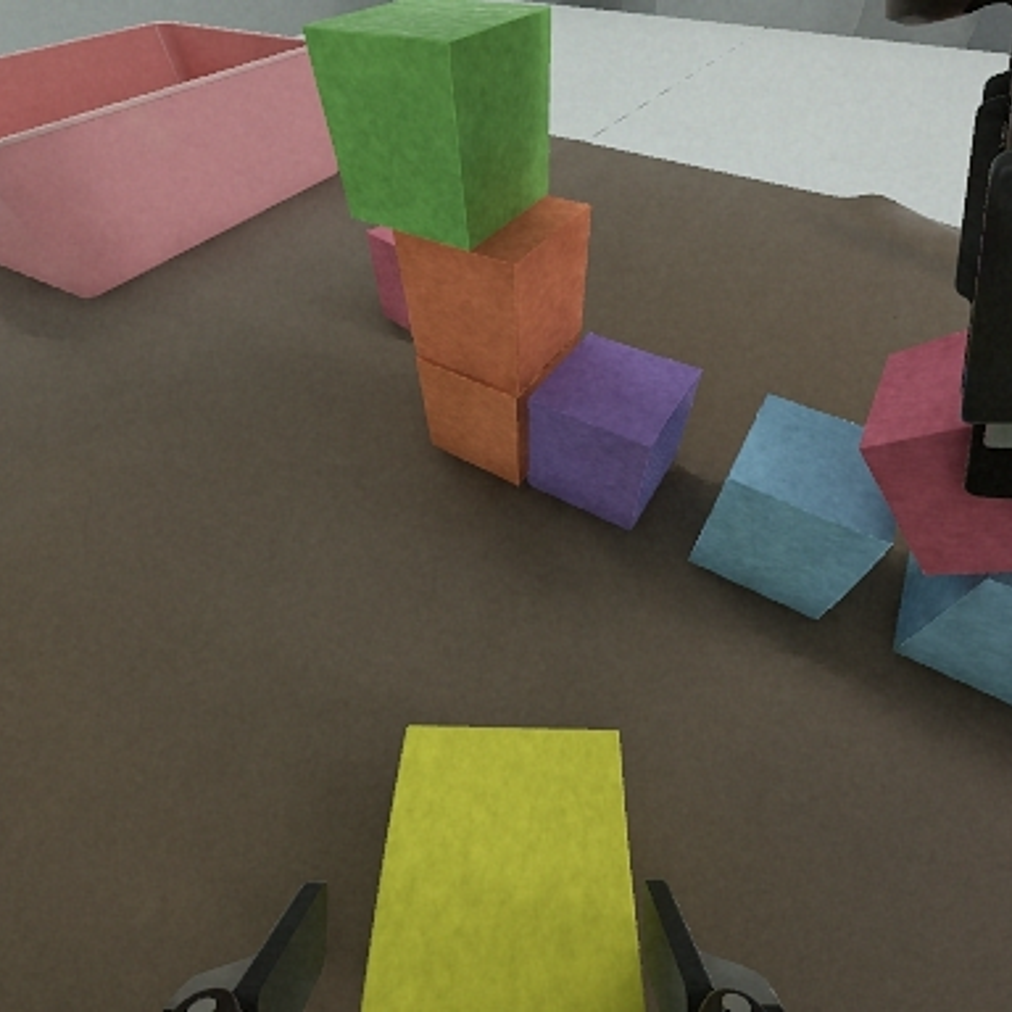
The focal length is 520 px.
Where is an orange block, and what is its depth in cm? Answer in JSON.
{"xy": [509, 288], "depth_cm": 20.5}
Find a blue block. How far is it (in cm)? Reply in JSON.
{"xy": [765, 523], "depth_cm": 21.5}
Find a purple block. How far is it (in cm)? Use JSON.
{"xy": [578, 415], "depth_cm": 23.6}
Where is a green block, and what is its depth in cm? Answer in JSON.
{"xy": [444, 117], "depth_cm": 17.1}
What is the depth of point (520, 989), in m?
0.115
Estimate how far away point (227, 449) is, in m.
0.312
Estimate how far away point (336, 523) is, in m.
0.277
